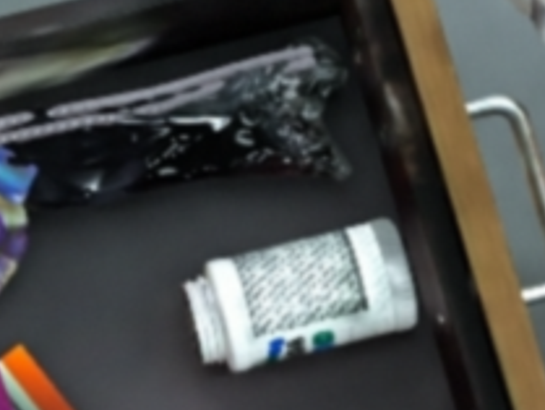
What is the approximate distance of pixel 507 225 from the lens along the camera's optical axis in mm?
3893

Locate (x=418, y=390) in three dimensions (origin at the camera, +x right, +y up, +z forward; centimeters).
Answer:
(6.8, -8.7, 310.7)

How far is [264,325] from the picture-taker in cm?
306.7

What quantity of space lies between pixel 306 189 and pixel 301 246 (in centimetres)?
6.4

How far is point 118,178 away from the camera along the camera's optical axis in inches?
122.77

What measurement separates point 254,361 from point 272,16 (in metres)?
0.18

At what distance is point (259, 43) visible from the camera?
3.16 meters

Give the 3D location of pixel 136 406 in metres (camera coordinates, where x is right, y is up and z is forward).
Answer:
(-0.063, -0.094, 3.102)

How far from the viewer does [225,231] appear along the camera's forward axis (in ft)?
10.28

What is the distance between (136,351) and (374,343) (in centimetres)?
11.1

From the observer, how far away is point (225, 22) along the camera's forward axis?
3137 millimetres

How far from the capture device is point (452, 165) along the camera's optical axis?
304.4cm

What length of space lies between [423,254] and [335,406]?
8.6 cm

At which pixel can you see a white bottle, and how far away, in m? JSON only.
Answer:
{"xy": [272, 299], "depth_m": 3.066}

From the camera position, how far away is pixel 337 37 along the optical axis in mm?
3166
